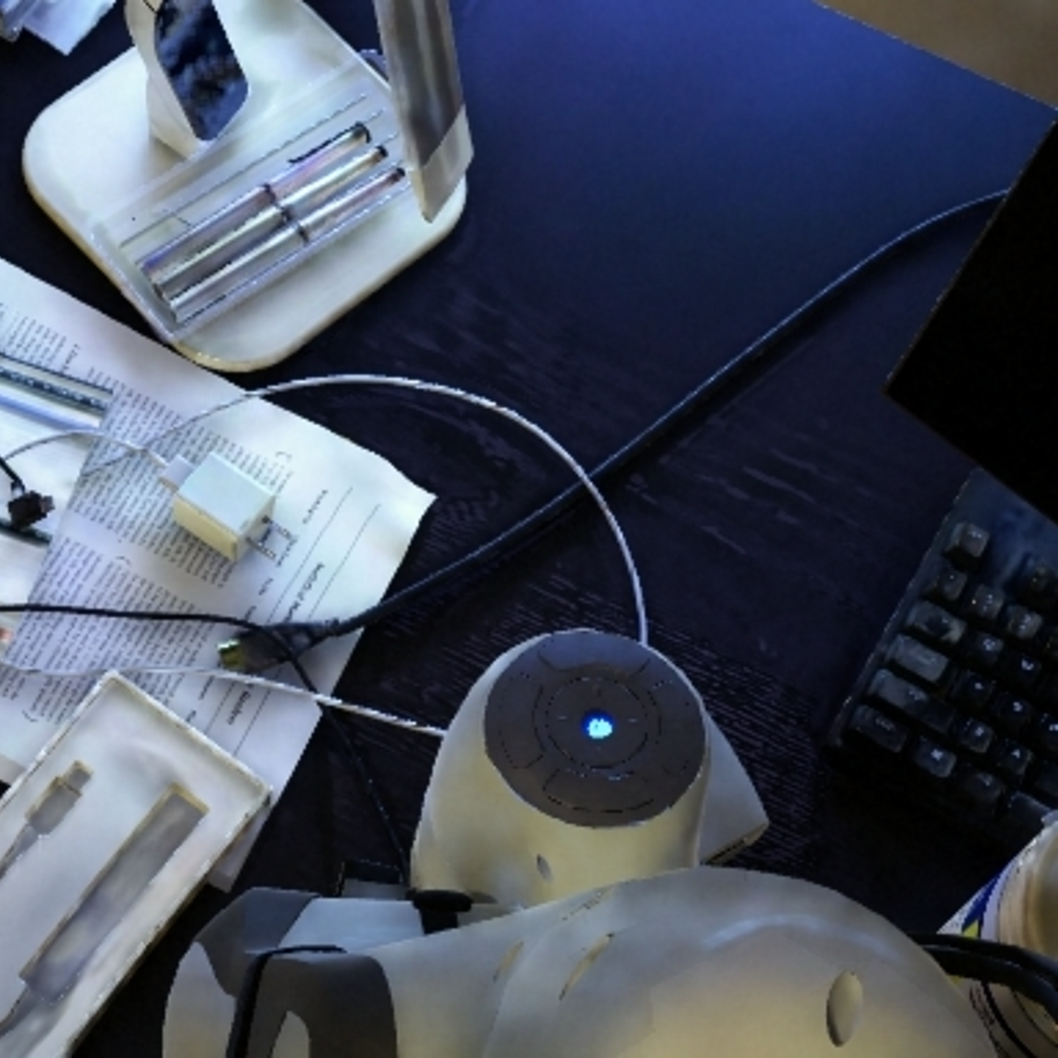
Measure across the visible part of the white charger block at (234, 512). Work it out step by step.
True size ≈ 3.7 cm
Edge pixels: (212, 545), (257, 482)
Size in pixels = √((257 − 212)² + (545 − 482)²) = 77 px
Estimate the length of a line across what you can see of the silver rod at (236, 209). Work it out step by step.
True size ≈ 13.4 cm
Edge pixels: (141, 272), (364, 126)
Size in pixels = √((364 − 141)² + (272 − 126)²) = 267 px
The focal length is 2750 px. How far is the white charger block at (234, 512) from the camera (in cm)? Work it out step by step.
Distance from the camera = focal length × true size / size in pixels = 2750 × 3.7 / 77 = 132.1 cm
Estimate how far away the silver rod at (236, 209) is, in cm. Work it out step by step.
Distance from the camera = focal length × true size / size in pixels = 2750 × 13.4 / 267 = 138.0 cm
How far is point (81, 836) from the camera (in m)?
1.21
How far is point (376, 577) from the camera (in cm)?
127.6
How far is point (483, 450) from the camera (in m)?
1.31
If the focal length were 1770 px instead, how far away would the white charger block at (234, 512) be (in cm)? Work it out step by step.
Distance from the camera = focal length × true size / size in pixels = 1770 × 3.7 / 77 = 85.1 cm
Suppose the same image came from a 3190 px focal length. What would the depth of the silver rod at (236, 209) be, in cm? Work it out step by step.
Distance from the camera = focal length × true size / size in pixels = 3190 × 13.4 / 267 = 160.1 cm
